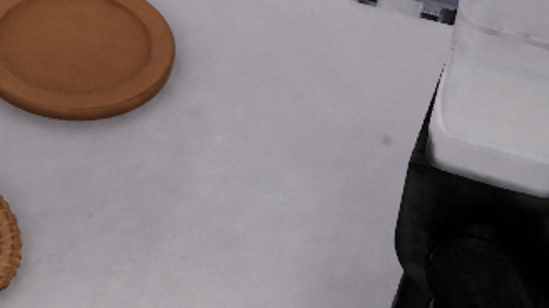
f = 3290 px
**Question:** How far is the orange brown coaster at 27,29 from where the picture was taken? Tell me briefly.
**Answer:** The camera is 1.47 m from the orange brown coaster at 27,29.

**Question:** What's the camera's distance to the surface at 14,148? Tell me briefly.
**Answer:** I'd say 1.42 m.

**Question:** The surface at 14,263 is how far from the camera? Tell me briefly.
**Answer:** Looks like 1.36 m.

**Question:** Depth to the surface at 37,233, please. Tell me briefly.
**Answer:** I'd say 1.38 m.

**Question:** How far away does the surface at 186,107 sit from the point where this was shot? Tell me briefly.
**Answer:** Roughly 1.45 m.

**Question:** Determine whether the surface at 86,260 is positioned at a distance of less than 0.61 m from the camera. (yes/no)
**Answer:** no

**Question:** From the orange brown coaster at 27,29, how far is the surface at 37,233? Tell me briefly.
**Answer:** About 0.13 m apart.

